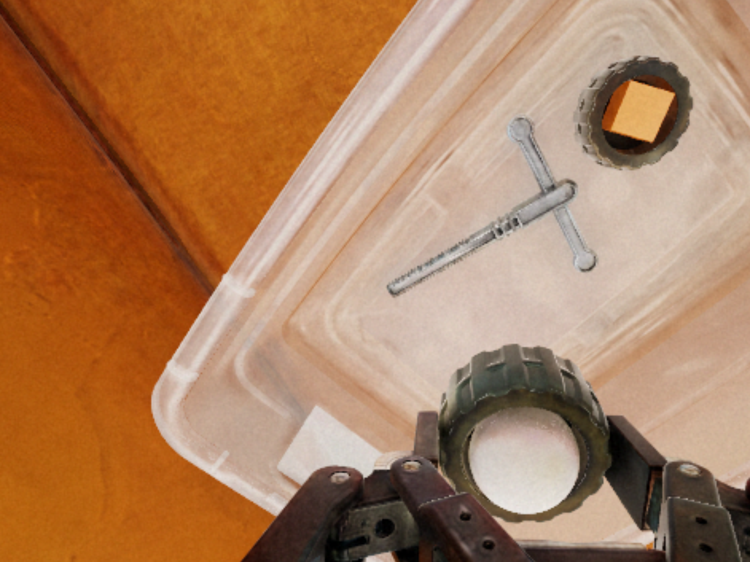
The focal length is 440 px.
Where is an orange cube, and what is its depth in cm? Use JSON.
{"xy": [637, 120], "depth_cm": 24.6}
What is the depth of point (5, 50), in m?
0.266
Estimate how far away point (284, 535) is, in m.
0.090
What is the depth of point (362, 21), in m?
0.271
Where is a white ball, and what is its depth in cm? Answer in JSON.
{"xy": [523, 444], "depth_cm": 13.5}
